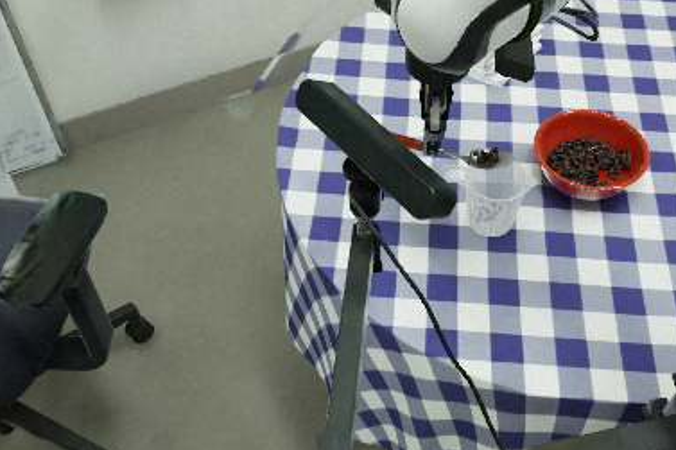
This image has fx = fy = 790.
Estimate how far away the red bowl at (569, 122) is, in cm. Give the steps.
Physical span ≈ 16.3 cm
Edge pixels: (534, 154), (648, 154)
Span in the image = 648 - 534 = 114 px
Distance = focal length · physical span / span in the image = 790 · 16.3 / 114 = 113.0 cm
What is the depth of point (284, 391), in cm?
177.1
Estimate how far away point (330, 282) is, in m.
1.04
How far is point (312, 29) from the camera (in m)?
2.31
